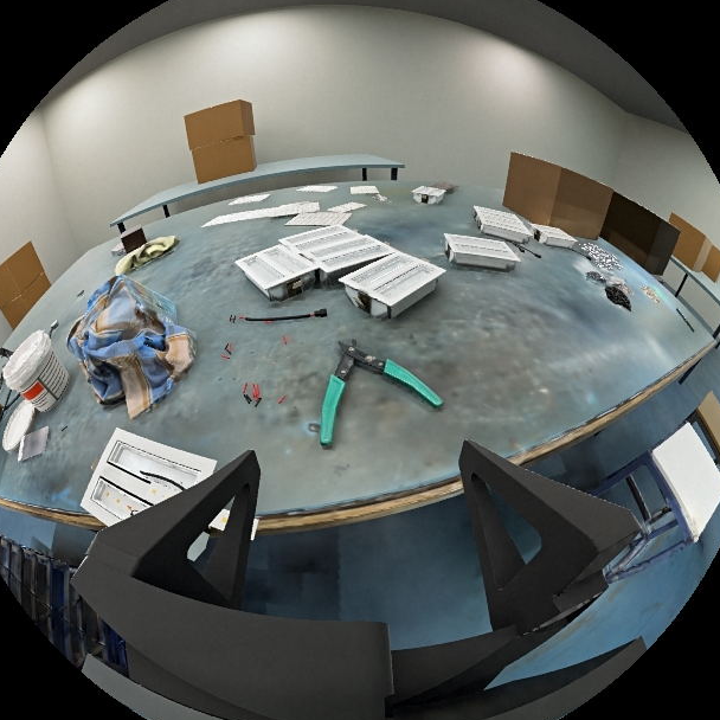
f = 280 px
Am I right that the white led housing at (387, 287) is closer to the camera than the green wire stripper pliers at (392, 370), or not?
nope

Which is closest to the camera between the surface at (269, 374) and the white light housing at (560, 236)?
the surface at (269, 374)

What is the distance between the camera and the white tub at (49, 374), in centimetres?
27.0 centimetres

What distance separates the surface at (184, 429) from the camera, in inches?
11.0 inches

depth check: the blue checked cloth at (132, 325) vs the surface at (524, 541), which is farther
the surface at (524, 541)

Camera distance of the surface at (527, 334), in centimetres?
39.3 centimetres

